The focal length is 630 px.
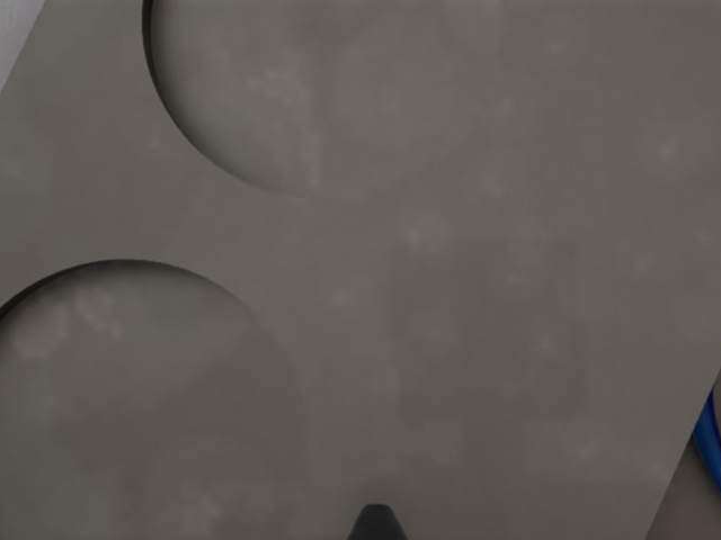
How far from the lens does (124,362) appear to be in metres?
0.151

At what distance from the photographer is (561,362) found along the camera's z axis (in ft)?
0.476

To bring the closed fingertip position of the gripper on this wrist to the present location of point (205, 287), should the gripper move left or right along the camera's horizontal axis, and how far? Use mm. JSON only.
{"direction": "left", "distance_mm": 39}

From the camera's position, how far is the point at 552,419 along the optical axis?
145 millimetres

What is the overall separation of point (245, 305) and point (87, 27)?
0.246 ft

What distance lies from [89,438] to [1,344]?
0.031 m

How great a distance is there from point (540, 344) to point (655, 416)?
0.031 metres

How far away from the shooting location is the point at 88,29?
15.0cm

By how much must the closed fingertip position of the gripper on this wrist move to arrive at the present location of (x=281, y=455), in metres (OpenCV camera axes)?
(-0.021, -0.003, 0.036)

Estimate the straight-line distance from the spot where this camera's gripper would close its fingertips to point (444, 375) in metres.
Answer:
0.045

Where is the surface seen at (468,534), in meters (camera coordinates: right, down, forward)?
(0.025, 0.061, 0.144)

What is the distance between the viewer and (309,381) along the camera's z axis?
0.480 ft

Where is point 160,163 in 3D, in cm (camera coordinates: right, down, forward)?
(-4.7, -2.5, 14.9)

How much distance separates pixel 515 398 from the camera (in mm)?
145

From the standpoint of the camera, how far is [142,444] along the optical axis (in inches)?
5.87

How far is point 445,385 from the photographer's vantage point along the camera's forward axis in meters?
0.146

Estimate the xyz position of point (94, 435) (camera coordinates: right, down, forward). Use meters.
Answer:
(-0.063, 0.039, 0.150)

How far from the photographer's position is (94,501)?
0.490 feet

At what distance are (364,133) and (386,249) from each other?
0.091ft

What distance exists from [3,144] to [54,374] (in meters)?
0.055

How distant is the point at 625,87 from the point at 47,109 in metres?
0.135
